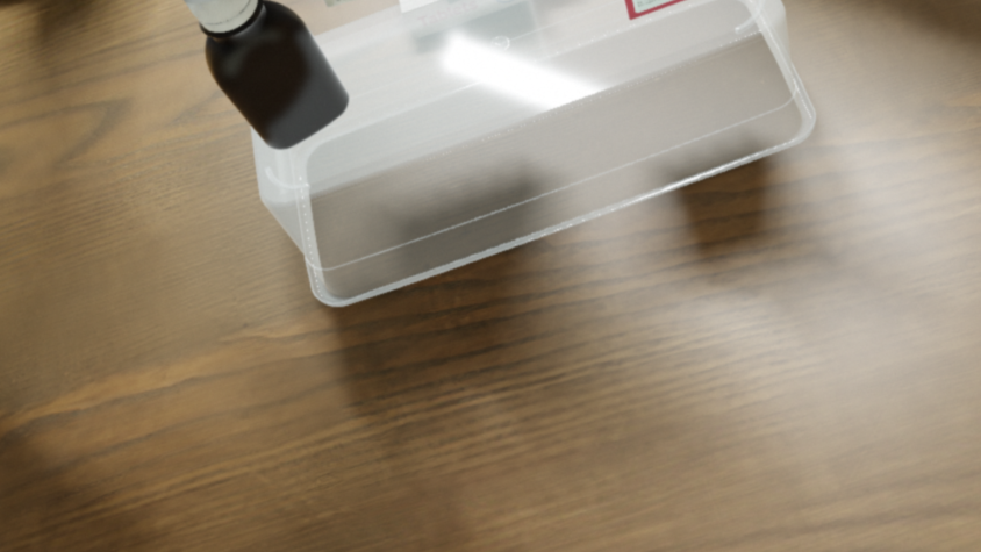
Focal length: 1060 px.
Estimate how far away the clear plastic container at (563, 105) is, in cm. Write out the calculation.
Real span ≈ 29.3 cm
Opposite edges: (260, 195), (784, 6)
Span in the image = sqrt((784 - 260)^2 + (195 - 6)^2) = 557 px
Depth = focal length * real span / span in the image = 1060 * 29.3 / 557 = 55.8 cm
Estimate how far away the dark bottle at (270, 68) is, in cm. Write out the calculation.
Real span ≈ 5.2 cm
Opposite edges: (227, 97), (314, 39)
Span in the image = sqrt((314 - 227)^2 + (97 - 39)^2) = 105 px
Depth = focal length * real span / span in the image = 1060 * 5.2 / 105 = 52.5 cm
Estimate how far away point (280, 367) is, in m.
0.619
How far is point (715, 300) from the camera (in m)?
0.578
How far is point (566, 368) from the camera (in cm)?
57.7
